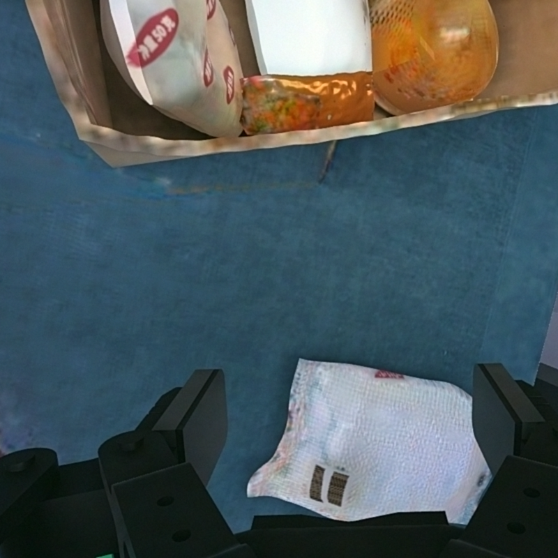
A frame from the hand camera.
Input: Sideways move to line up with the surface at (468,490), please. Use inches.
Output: right: 3.3 inches
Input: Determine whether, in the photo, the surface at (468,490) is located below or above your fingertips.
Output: below
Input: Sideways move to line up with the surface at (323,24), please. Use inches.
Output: left: 0.5 inches
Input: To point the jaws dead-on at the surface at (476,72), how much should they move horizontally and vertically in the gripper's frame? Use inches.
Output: right: 2.8 inches, up: 4.4 inches
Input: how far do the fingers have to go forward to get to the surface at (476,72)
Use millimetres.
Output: 172 millimetres
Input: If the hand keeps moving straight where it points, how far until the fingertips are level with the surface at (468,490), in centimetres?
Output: 19.6 centimetres
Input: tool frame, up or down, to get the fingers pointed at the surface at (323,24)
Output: up
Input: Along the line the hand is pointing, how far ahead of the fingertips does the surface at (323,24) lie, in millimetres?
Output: 135 millimetres
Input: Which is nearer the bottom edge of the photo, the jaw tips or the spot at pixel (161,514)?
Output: the spot at pixel (161,514)
